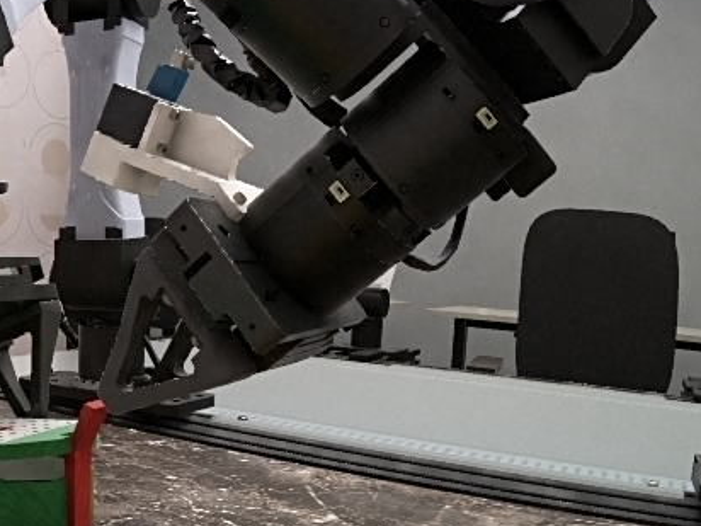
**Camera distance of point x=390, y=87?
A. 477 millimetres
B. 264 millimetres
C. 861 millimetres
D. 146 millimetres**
B.

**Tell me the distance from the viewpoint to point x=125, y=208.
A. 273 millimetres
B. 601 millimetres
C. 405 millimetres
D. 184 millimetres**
B.

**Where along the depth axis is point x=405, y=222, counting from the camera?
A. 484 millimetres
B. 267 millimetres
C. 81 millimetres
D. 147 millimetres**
B.

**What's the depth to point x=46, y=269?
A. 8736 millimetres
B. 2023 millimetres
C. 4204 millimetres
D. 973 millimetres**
D.

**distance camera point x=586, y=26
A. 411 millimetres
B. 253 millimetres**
B.

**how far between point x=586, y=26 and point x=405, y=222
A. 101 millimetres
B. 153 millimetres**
A.

